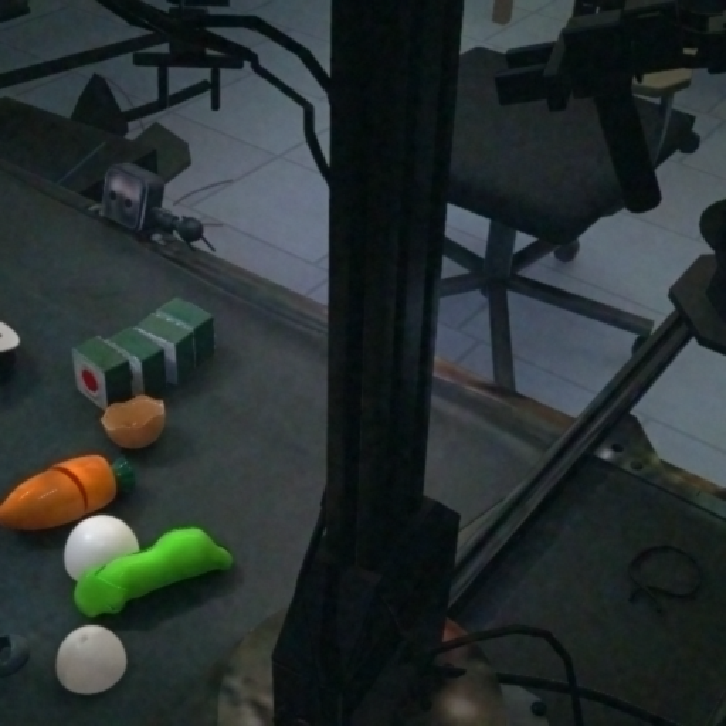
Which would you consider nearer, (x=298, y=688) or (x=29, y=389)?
(x=298, y=688)

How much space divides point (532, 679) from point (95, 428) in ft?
1.209

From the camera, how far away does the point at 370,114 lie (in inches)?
11.91

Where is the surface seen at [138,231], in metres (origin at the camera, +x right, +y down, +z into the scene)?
(-0.190, -0.111, 0.953)

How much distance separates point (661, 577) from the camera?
2.246 feet

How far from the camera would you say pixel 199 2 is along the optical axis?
100.5 centimetres

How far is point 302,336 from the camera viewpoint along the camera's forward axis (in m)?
0.846

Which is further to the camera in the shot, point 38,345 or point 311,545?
point 38,345

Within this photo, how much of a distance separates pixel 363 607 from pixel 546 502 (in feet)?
1.130

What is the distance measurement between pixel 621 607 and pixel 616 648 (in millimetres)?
31

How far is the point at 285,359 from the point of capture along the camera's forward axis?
829 millimetres

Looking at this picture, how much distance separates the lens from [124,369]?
760 mm

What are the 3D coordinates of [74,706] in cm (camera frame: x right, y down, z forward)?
(-15.1, 18.0, 58.9)

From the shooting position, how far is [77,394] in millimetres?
784

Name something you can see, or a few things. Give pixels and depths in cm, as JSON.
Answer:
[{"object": "orange carrot", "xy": [116, 477], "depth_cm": 69.5}, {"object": "green box", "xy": [206, 346], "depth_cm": 81.3}, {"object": "green sushi slice", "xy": [135, 349], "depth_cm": 76.9}, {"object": "green vegetable", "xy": [160, 560], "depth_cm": 63.3}]

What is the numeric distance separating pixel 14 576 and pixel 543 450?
35.1cm

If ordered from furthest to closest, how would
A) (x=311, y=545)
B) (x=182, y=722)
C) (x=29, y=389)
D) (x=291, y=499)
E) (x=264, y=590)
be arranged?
(x=29, y=389) > (x=291, y=499) > (x=264, y=590) > (x=182, y=722) > (x=311, y=545)

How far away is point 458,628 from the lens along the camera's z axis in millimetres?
517
